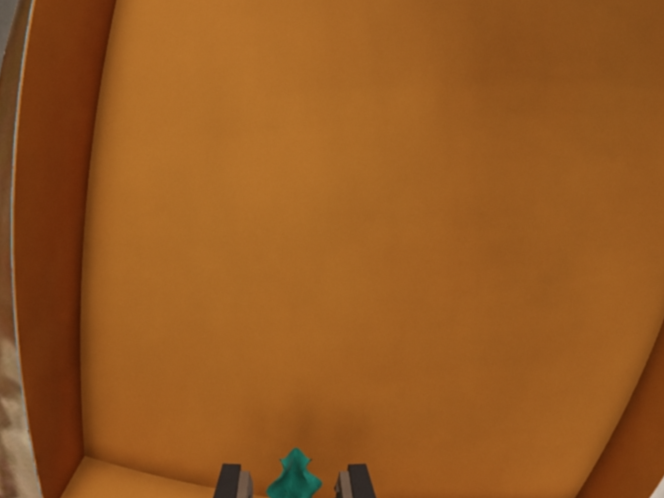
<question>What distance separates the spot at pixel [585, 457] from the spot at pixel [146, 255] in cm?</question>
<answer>I'd say 16.9 centimetres.</answer>
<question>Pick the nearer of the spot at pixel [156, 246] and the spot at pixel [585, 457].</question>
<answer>The spot at pixel [156, 246].</answer>
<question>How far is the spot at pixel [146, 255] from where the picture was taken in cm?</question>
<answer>It's 11.5 centimetres away.</answer>
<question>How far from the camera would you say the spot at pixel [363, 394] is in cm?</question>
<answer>It's about 13.1 centimetres away.</answer>
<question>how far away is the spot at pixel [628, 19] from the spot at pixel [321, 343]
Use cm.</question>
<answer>That's roughly 12.9 centimetres.</answer>
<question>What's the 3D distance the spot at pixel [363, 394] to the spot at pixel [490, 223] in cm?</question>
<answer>approx 6.0 centimetres</answer>
